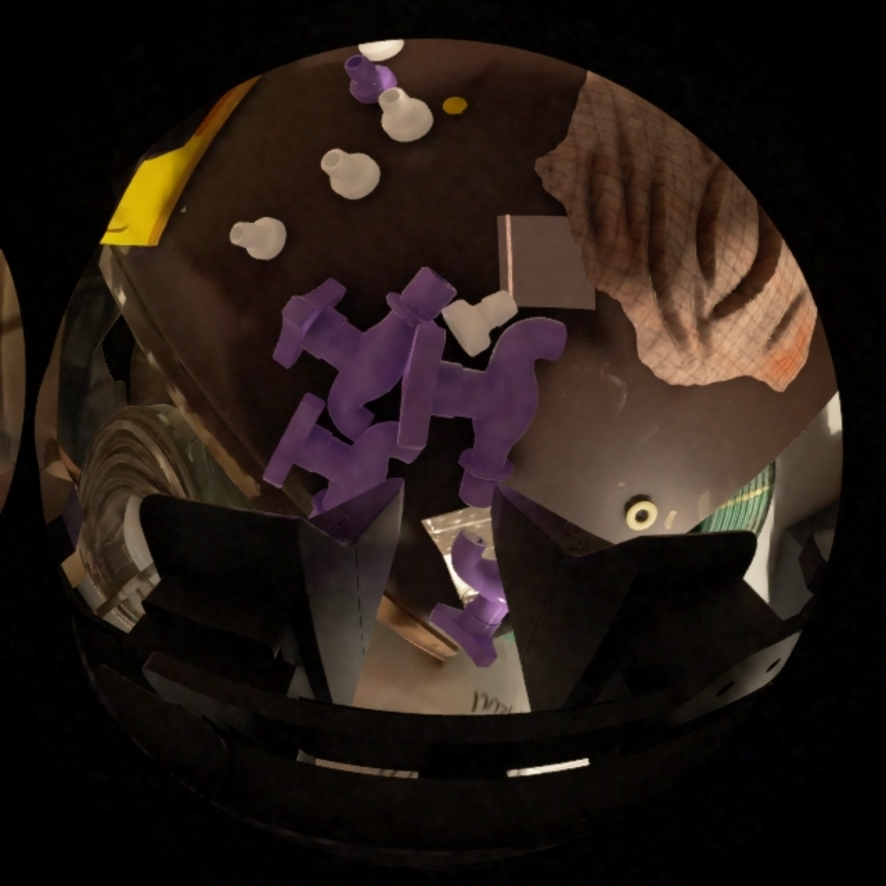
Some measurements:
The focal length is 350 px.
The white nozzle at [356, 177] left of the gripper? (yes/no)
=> yes
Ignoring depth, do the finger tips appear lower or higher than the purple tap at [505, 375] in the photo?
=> lower
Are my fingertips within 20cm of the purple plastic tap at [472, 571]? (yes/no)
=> yes
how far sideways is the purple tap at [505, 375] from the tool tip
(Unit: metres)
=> right: 0.024
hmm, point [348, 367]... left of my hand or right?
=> left
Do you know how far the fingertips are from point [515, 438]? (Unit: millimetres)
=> 49
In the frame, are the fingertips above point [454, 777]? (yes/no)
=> yes
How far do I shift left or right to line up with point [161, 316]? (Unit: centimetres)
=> left: 22.2
